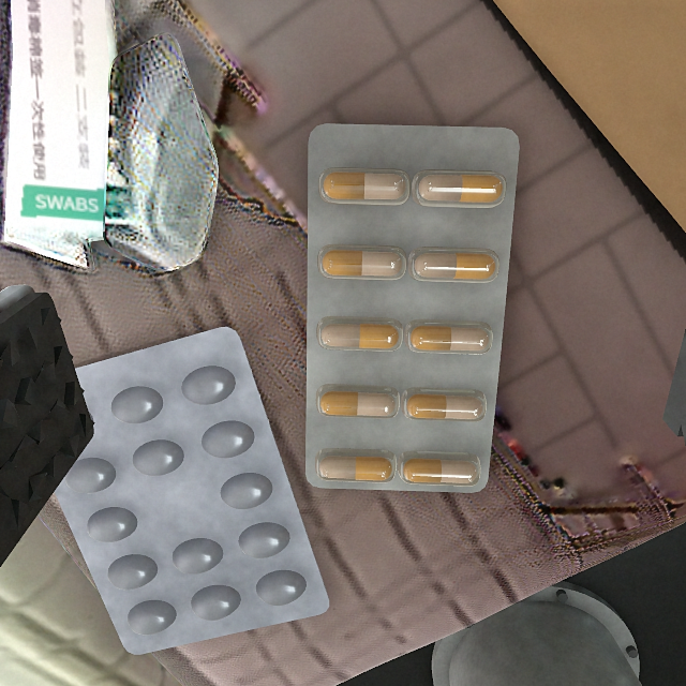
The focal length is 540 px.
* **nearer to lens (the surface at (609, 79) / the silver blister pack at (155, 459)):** The surface at (609, 79)
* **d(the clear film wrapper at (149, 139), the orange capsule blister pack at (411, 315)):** 8.3 centimeters
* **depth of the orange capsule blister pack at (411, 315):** 15.1 centimeters
